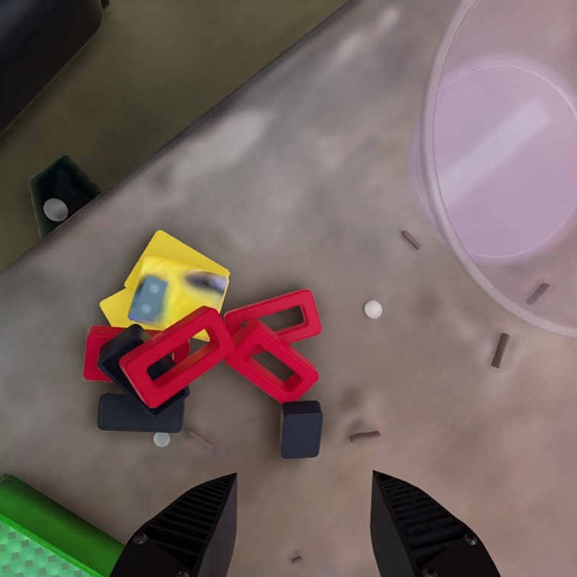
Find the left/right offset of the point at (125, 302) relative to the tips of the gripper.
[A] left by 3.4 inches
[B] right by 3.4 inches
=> A
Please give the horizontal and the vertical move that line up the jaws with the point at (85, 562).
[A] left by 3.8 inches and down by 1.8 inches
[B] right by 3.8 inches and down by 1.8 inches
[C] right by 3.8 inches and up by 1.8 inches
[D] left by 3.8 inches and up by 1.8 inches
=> A
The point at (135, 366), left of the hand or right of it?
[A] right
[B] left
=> B
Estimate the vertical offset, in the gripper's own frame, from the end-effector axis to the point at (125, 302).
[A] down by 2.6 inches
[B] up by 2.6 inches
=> B
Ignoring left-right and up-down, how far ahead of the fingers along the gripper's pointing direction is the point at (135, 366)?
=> 0.7 inches
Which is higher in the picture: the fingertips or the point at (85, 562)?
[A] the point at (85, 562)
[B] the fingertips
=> B
